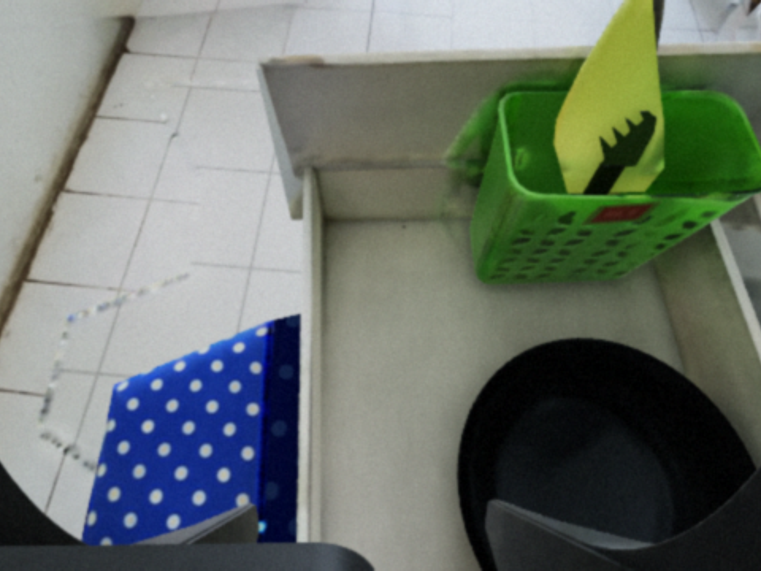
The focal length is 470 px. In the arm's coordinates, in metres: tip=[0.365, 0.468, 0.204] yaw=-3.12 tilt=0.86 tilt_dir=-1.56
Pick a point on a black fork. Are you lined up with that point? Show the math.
Black fork: at (614, 156)
Going straight down, the gripper lands at: (362, 502)
Gap right in the picture ≈ 0.181 m
Gap up in the picture ≈ 0.223 m
Picture right, in the arm's axes = (cos(yaw), sin(yaw)) = (cos(-3.12), sin(-3.12)) = (-1.000, -0.022)
Picture up, in the arm's axes = (-sin(yaw), cos(yaw)) = (0.022, -1.000)
Move = gap right × picture right + gap up × picture up = 0.181 × (-1.000, -0.022) + 0.223 × (0.022, -1.000) = (-0.176, -0.227) m
New position = tip + move = (0.365, 0.468) + (-0.176, -0.227) = (0.189, 0.241) m
Distance to move = √((-0.176)² + (-0.227)²) = 0.287 m
Lined up (within 0.02 m)? 0.287 ≥ 0.02, so no
